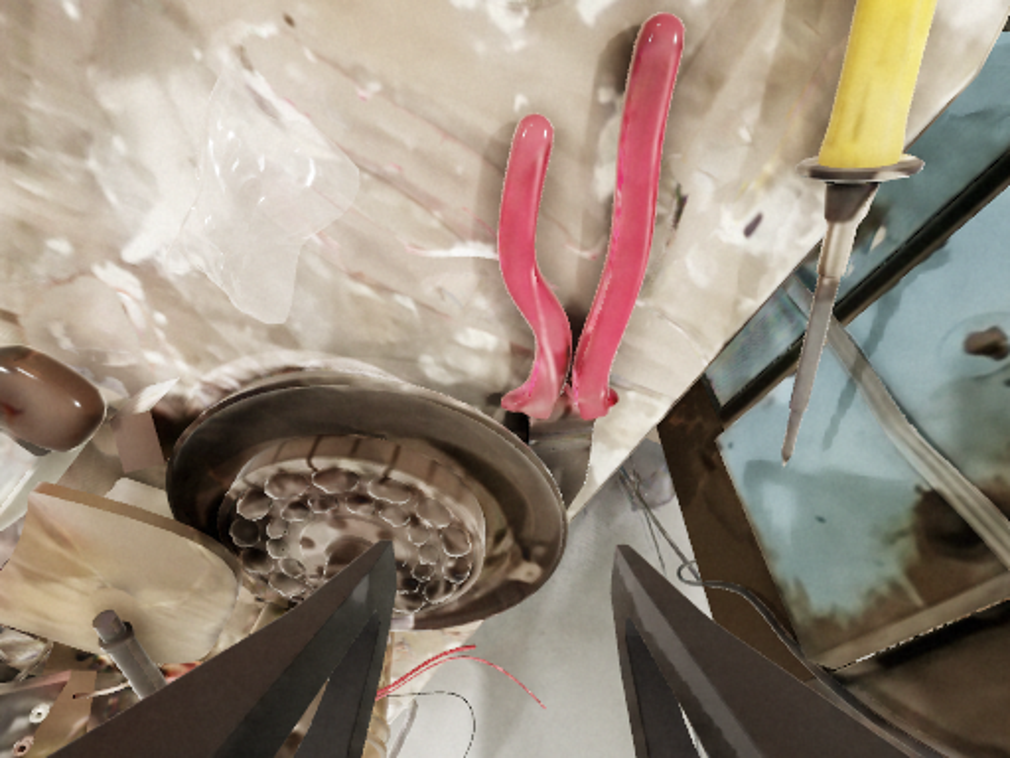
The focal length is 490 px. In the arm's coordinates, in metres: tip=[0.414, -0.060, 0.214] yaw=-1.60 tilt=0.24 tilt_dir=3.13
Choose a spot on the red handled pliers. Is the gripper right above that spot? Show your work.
Red handled pliers: at (614, 301)
Spot straight below the gripper: (509, 311)
Offset right in the image ≈ 0.040 m
Offset up in the image ≈ 0.014 m
Image right, in the arm's axes = (cos(yaw), sin(yaw)) = (cos(-1.60), sin(-1.60)) = (-0.029, -1.000)
Image up, in the arm's axes = (-sin(yaw), cos(yaw)) = (1.000, -0.029)
Move = offset right × image right + offset up × image up = 0.040 × (-0.029, -1.000) + 0.014 × (1.000, -0.029) = (0.013, -0.040) m
Goal = tip + move = (0.414, -0.060) + (0.013, -0.040) = (0.427, -0.100) m
Length of the move = √(0.013² + (-0.040)²) = 0.042 m
Lined up (within 0.02 m)? 0.042 ≥ 0.02, so no
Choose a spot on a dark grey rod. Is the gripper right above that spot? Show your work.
Dark grey rod: at (117, 630)
Spot straight below the gripper: (509, 311)
Offset right in the image ≈ -0.176 m
Offset up in the image ≈ -0.124 m
Image right, in the arm's axes = (cos(yaw), sin(yaw)) = (cos(-1.60), sin(-1.60)) = (-0.029, -1.000)
Image up, in the arm's axes = (-sin(yaw), cos(yaw)) = (1.000, -0.029)
Move = offset right × image right + offset up × image up = -0.176 × (-0.029, -1.000) + (-0.124) × (1.000, -0.029) = (-0.119, 0.180) m
Goal = tip + move = (0.414, -0.060) + (-0.119, 0.180) = (0.295, 0.120) m
Length of the move = √((-0.119)² + 0.180²) = 0.216 m
Lined up (within 0.02 m)? 0.216 ≥ 0.02, so no
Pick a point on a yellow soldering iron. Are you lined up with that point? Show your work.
Yellow soldering iron: at (880, 56)
Spot straight below the gripper: (509, 311)
Offset right in the image ≈ 0.100 m
Offset up in the image ≈ 0.092 m
Image right, in the arm's axes = (cos(yaw), sin(yaw)) = (cos(-1.60), sin(-1.60)) = (-0.029, -1.000)
Image up, in the arm's axes = (-sin(yaw), cos(yaw)) = (1.000, -0.029)
Move = offset right × image right + offset up × image up = 0.100 × (-0.029, -1.000) + 0.092 × (1.000, -0.029) = (0.089, -0.103) m
Goal = tip + move = (0.414, -0.060) + (0.089, -0.103) = (0.503, -0.163) m
Length of the move = √(0.089² + (-0.103)²) = 0.136 m
Lined up (within 0.02 m)? 0.136 ≥ 0.02, so no
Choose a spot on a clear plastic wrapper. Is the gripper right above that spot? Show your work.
Clear plastic wrapper: at (285, 202)
Spot straight below the gripper: (509, 311)
Offset right in the image ≈ -0.075 m
Offset up in the image ≈ 0.051 m
Image right, in the arm's axes = (cos(yaw), sin(yaw)) = (cos(-1.60), sin(-1.60)) = (-0.029, -1.000)
Image up, in the arm's axes = (-sin(yaw), cos(yaw)) = (1.000, -0.029)
Move = offset right × image right + offset up × image up = -0.075 × (-0.029, -1.000) + 0.051 × (1.000, -0.029) = (0.053, 0.074) m
Goal = tip + move = (0.414, -0.060) + (0.053, 0.074) = (0.467, 0.014) m
Length of the move = √(0.053² + 0.074²) = 0.091 m
Lined up (within 0.02 m)? 0.091 ≥ 0.02, so no
